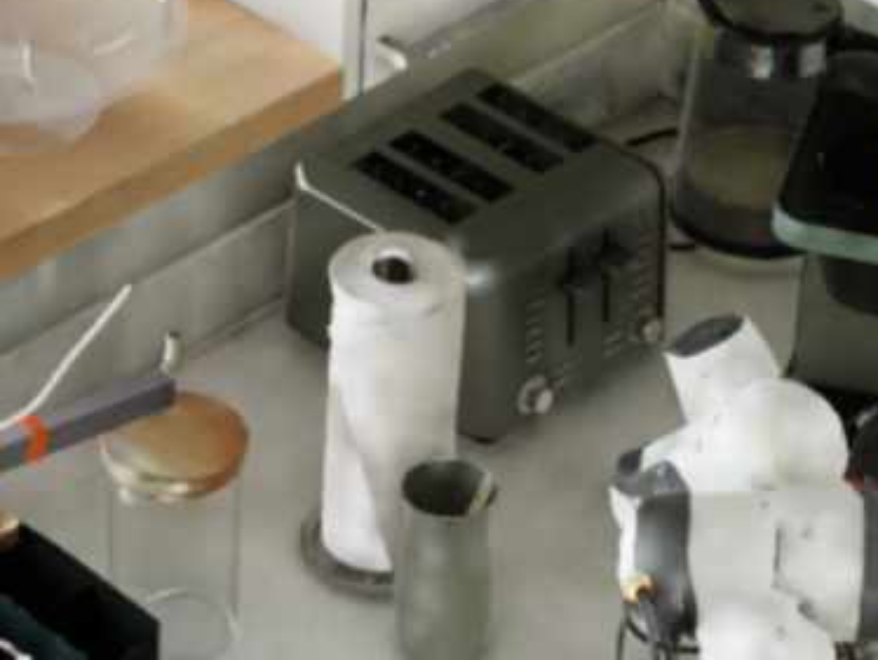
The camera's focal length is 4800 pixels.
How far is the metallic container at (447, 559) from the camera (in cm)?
402.6
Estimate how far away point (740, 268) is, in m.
4.546
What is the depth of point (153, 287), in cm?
429.7
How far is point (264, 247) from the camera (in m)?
4.399
